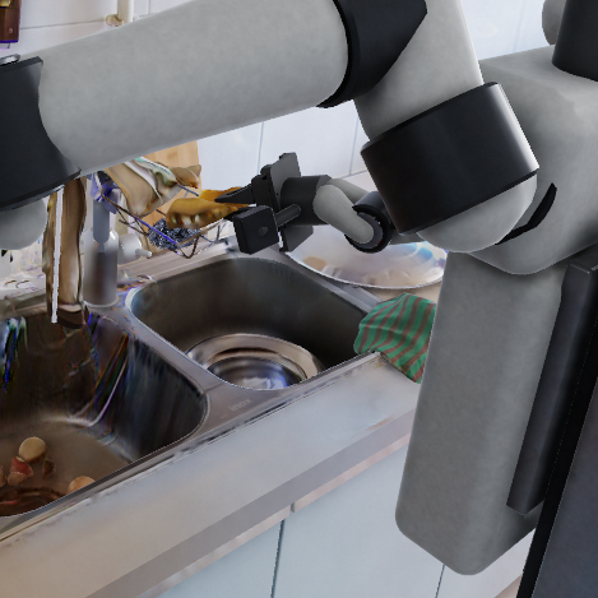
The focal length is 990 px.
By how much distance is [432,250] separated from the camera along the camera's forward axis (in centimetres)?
164.0

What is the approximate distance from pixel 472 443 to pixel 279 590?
597 mm

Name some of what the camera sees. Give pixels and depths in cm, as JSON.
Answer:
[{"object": "tap", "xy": [103, 186], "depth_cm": 130.5}]

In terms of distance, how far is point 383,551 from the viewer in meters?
1.45

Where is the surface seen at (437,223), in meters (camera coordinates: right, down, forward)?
(0.083, -0.045, 0.586)

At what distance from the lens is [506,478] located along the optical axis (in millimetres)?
763

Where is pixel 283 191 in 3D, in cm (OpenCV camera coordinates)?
(-1.7, -12.0, 110.7)

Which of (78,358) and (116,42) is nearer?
(116,42)

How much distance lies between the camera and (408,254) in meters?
1.59

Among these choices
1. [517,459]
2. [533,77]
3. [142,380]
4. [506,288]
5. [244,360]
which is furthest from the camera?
[244,360]

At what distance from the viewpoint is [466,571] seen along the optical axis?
80.9 cm

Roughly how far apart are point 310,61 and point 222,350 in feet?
3.11

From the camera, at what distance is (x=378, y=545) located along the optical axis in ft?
4.68

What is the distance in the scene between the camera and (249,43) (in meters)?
0.52

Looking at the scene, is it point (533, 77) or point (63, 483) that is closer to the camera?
point (533, 77)

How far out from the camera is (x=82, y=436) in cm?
144.2

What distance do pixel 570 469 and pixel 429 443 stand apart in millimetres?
112

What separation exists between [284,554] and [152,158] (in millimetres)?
618
